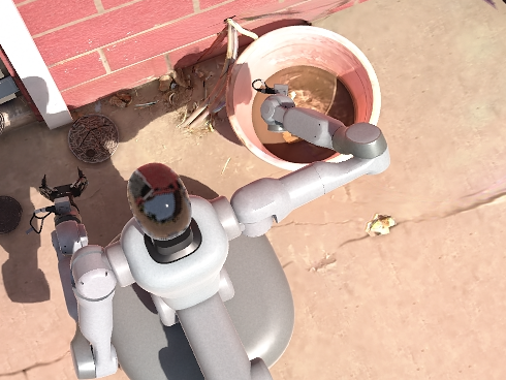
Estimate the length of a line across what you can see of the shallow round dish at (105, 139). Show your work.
Physical span ≈ 15.9 cm
Edge pixels: (68, 138), (118, 138)
Span in the image = 118 - 68 = 50 px
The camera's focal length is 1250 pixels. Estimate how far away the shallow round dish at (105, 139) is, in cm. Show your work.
Distance from the camera = focal length * physical span / span in the image = 1250 * 15.9 / 50 = 397.5 cm
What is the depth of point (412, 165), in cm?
399.1
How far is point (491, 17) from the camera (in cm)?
411.8
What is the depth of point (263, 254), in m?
3.662
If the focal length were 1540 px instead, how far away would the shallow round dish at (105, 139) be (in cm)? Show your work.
Distance from the camera = focal length * physical span / span in the image = 1540 * 15.9 / 50 = 489.7 cm
